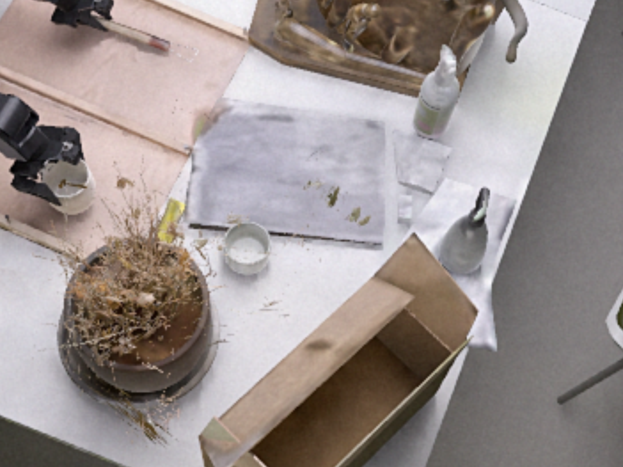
Operator: Give me the depth of the plant pot at (139, 338). Give it in meters. No need to be exact. Return JSON.
Robot: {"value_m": 1.6}
Operator: please estimate depth for the cardboard box at (380, 347)
Give it in meters. No need to be exact. Return JSON.
Robot: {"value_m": 1.9}
Operator: How far is pixel (352, 425) from where the picture was taken in meters? No need to be exact. Return JSON.
Robot: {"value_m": 1.8}
Operator: What is the depth value of pixel (268, 47) in meters? No need to be exact. Return JSON.
Robot: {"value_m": 2.1}
